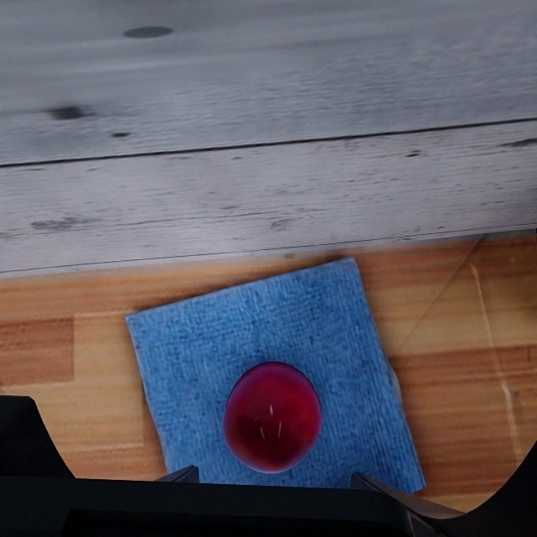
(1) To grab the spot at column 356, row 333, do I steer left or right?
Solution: right
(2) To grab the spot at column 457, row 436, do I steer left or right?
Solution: right
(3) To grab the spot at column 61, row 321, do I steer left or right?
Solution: left
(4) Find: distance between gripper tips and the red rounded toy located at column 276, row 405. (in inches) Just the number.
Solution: 0.9
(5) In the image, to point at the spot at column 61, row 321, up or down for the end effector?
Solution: up
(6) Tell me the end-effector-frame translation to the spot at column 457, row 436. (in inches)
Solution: right: 3.1, then down: 1.0, then forward: 1.8
